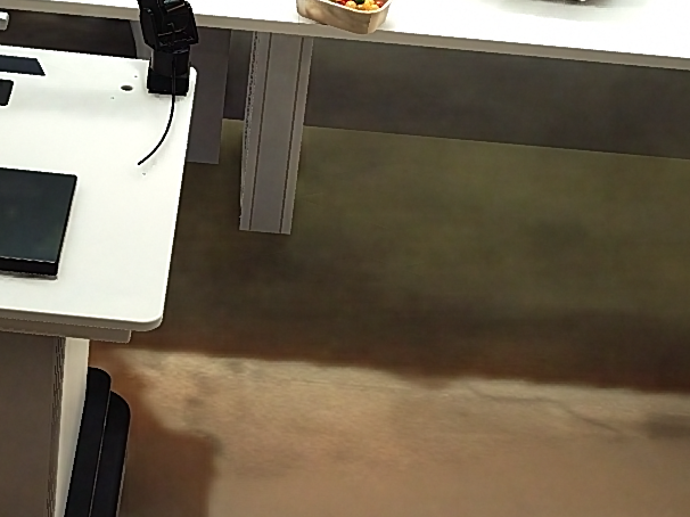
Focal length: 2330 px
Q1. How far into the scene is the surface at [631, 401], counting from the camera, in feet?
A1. Approximately 14.7 ft

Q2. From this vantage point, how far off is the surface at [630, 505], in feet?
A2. Approximately 13.8 ft

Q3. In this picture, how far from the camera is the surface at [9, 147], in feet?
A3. Approximately 11.6 ft

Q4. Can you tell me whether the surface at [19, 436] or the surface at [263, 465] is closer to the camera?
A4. The surface at [19, 436]

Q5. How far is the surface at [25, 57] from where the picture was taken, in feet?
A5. Approximately 12.5 ft

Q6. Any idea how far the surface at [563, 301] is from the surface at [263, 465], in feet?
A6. Approximately 2.8 ft

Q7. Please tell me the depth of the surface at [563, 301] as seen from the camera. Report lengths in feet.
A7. Approximately 15.6 ft

